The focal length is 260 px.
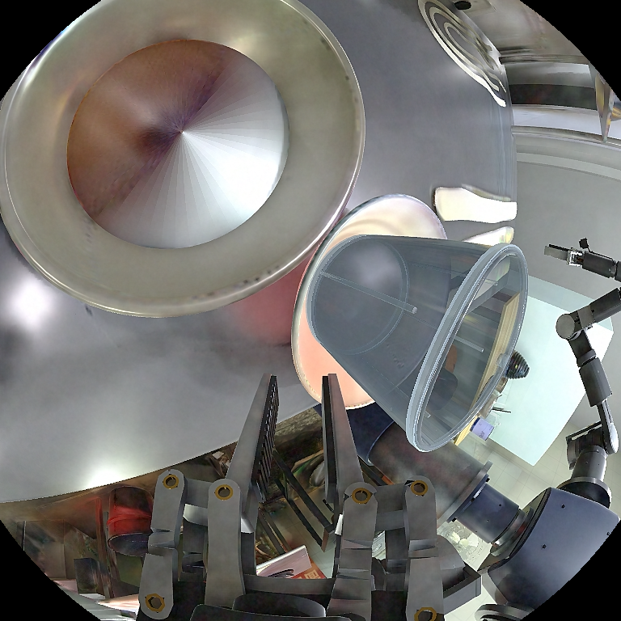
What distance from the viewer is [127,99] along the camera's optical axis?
101 mm

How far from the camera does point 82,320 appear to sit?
158 mm

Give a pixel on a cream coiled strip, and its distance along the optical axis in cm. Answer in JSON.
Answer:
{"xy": [503, 103], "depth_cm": 40.0}

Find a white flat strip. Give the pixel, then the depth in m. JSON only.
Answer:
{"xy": [463, 207], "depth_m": 0.383}

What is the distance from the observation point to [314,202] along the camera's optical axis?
0.168 meters

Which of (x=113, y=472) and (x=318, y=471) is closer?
(x=113, y=472)

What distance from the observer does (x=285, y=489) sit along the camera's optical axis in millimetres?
1438

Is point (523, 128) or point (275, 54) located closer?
point (275, 54)

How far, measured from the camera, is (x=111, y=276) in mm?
115

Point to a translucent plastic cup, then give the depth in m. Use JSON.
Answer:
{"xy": [461, 295], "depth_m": 0.103}

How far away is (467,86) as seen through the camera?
30.8 centimetres

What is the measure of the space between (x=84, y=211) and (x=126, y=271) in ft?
0.192

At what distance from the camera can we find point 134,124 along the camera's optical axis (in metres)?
0.113

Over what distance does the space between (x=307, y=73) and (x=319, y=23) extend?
45 mm

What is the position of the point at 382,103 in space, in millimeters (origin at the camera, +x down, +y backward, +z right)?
(-255, -236, 88)

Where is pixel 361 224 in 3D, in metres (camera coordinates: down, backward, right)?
(-0.078, -0.221, 0.046)

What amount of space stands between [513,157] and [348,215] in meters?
0.774

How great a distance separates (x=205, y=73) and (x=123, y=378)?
0.873 ft

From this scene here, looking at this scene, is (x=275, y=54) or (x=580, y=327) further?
(x=580, y=327)

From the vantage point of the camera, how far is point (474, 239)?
0.442 metres

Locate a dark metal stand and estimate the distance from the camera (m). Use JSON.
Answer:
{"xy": [326, 545], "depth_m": 1.042}
